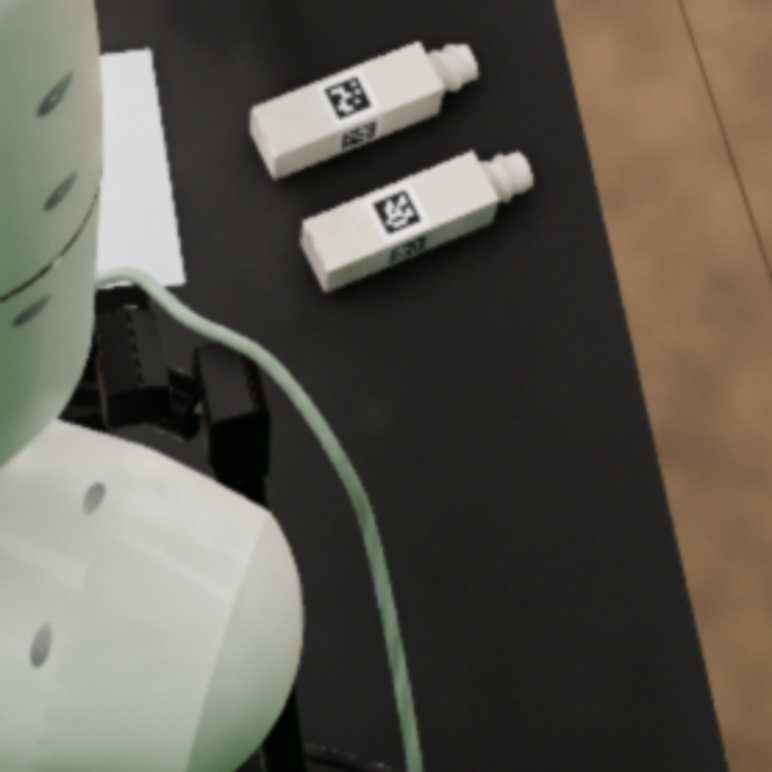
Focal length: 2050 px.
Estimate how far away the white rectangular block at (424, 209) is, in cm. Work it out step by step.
Physical size ≈ 12.8 cm
Edge pixels: (308, 259), (528, 166)
Size in the image = √((528 - 308)² + (259 - 166)²) = 239 px
Depth = focal length · physical size / size in the image = 2050 · 12.8 / 239 = 109.8 cm
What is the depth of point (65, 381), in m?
0.536
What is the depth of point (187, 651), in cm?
59.7
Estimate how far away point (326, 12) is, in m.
1.155
